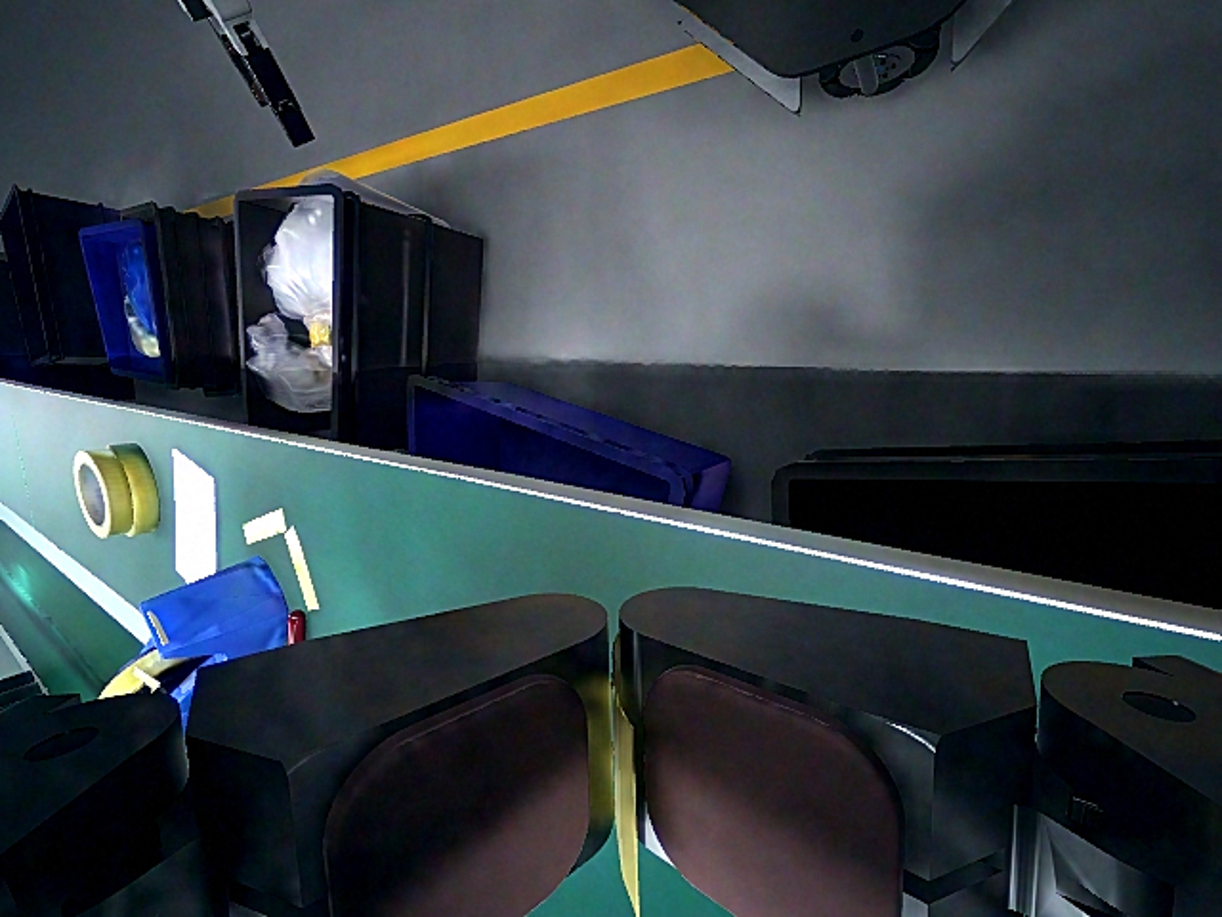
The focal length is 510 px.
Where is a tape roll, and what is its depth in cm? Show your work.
Location: (105, 470)
Edge pixels: (95, 449), (112, 536)
Size in pixels = √((112 − 95)² + (536 − 449)²) = 89 px
Actual size ≈ 10.1 cm
Distance = focal length × actual size / size in pixels = 510 × 10.1 / 89 = 57.9 cm
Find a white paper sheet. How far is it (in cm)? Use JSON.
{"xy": [199, 522], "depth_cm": 53.7}
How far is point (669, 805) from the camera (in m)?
0.07
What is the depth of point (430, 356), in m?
1.20
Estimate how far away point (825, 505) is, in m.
0.83
